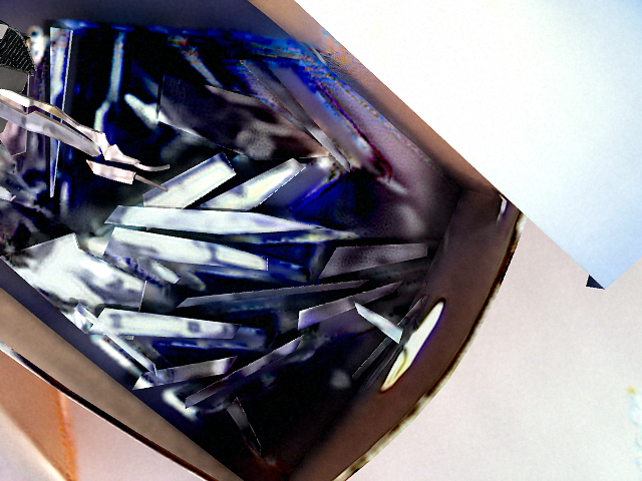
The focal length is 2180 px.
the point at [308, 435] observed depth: 1.6 m
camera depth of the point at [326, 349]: 1.6 m
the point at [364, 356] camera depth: 1.6 m
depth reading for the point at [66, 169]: 1.6 m
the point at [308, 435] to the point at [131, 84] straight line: 0.3 m
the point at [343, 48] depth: 1.5 m
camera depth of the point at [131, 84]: 1.6 m
